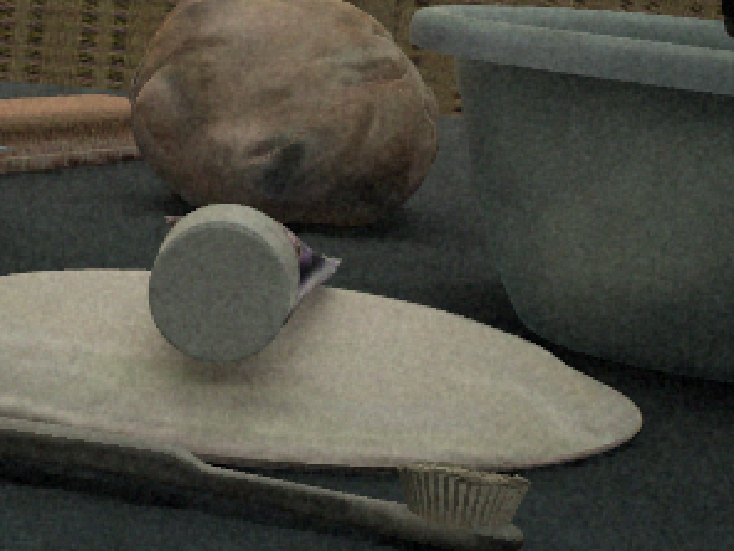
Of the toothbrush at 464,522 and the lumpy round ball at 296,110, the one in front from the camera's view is the toothbrush.
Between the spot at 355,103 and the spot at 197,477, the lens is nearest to the spot at 197,477.
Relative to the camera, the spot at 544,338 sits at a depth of 77.4 centimetres.
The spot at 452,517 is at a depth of 49.9 centimetres.
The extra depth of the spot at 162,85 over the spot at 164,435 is 40.8 centimetres.
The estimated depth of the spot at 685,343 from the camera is 71.9 centimetres.
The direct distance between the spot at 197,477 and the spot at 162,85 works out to 46.8 centimetres.
